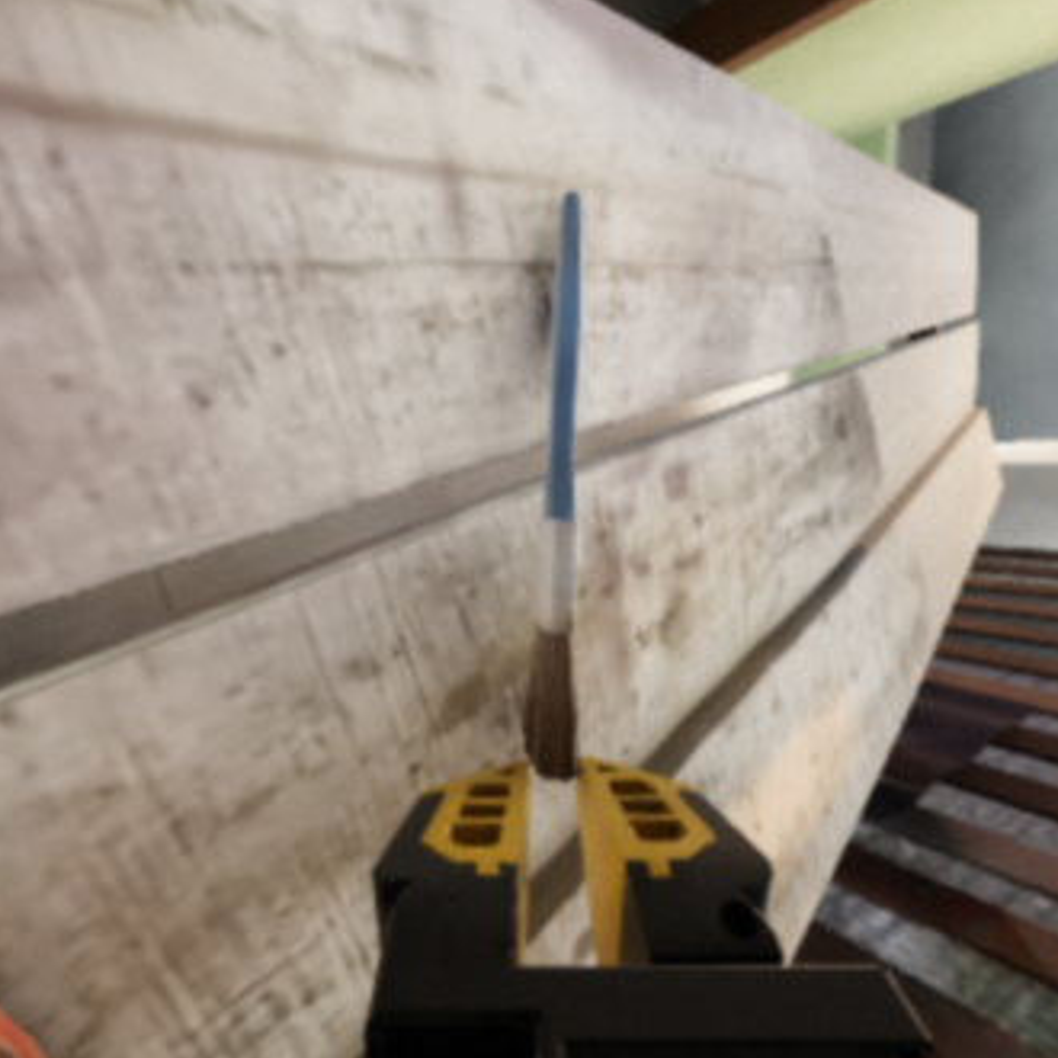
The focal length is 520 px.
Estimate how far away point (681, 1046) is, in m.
0.064
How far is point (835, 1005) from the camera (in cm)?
6.7
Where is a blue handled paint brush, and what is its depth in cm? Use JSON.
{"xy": [543, 745], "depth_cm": 14.6}
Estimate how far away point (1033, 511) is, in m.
1.084
